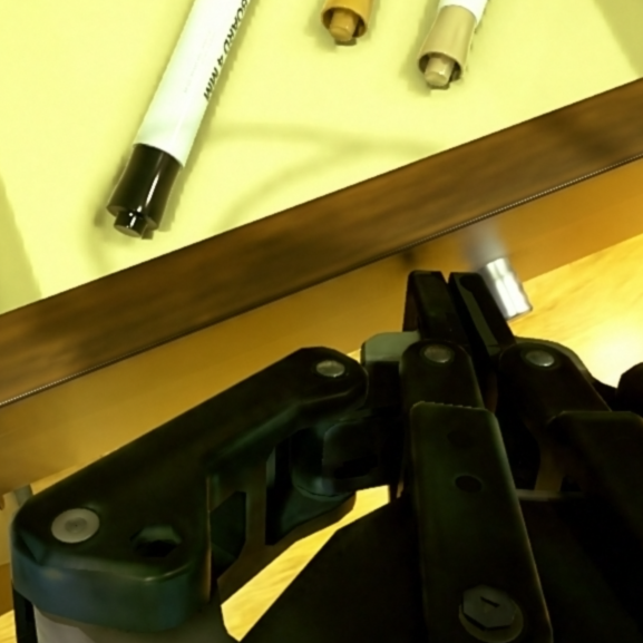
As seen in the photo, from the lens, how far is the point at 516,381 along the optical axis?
0.120 m

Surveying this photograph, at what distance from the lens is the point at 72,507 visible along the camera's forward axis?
88 millimetres

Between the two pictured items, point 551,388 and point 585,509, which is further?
point 551,388

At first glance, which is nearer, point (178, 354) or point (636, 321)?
point (178, 354)

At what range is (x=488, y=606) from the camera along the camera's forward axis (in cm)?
7.3

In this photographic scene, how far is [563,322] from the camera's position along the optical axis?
128.0cm

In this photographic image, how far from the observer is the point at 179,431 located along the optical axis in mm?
102

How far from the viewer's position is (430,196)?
0.148 m

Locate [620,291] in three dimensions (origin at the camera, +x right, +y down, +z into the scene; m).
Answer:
(0.516, -0.053, 1.301)

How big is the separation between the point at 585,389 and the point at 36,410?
0.102 metres

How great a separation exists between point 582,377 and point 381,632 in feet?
0.199

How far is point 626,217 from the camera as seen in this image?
226 millimetres

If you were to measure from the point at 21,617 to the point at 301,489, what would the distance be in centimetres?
4.8

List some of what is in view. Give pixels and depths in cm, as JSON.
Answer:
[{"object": "board marker", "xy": [204, 38], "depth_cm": 25.4}]

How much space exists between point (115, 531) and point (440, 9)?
0.791ft

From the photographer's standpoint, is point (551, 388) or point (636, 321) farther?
point (636, 321)

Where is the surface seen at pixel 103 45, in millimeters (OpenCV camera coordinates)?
(-80, -101, 270)

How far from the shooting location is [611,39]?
0.288 metres
